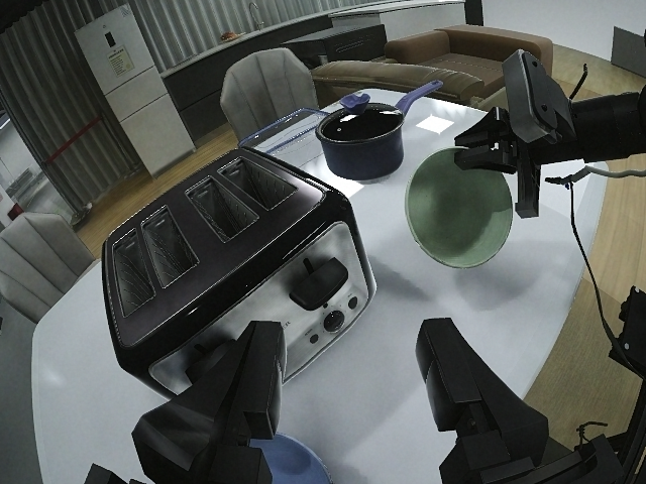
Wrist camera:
In this image, the depth of the green bowl near column 437, row 188 is roughly 333 mm.
Relative to the camera, the dark blue saucepan near column 338, row 162 is deeper than pixel column 463, row 421 by 440 mm.
The depth at the cookware near column 347, row 128 is 483 mm.
In this image, the depth of pixel column 471, row 386 is roughly 81 mm.
Pixel column 245, row 179 appears at a camera distance of 369 mm.
